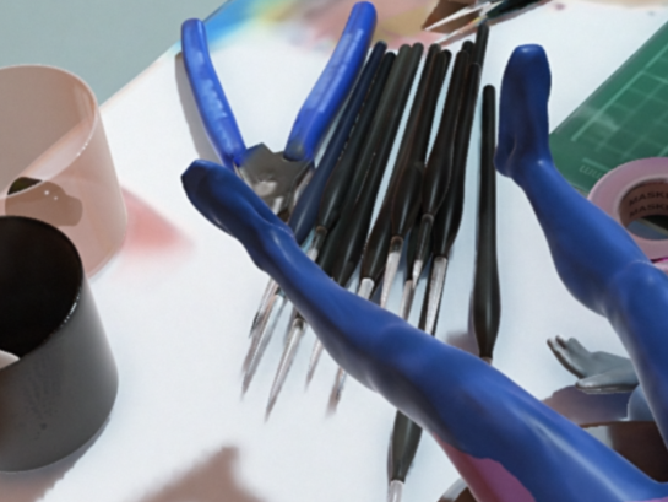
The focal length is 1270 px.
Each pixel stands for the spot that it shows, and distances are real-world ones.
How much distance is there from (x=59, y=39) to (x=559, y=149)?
4.482 ft

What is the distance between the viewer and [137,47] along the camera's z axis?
169.2 cm

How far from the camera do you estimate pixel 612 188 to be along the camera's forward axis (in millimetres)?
426

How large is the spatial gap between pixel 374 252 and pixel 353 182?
0.139ft

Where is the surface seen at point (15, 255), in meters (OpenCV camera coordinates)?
(-0.105, 0.002, 0.413)

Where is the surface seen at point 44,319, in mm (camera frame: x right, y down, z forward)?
(-101, 24, 436)

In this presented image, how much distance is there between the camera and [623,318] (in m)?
0.316

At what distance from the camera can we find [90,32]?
172.8 centimetres

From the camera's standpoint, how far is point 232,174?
1.145 feet

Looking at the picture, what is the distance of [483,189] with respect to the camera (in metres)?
0.452

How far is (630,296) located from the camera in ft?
1.041

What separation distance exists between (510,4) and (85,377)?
0.246 meters

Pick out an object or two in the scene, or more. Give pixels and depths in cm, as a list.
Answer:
- blue-handled pliers (224,131): 47.8 cm
- paintbrush (368,195): 45.5 cm

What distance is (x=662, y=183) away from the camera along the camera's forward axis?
1.389 feet
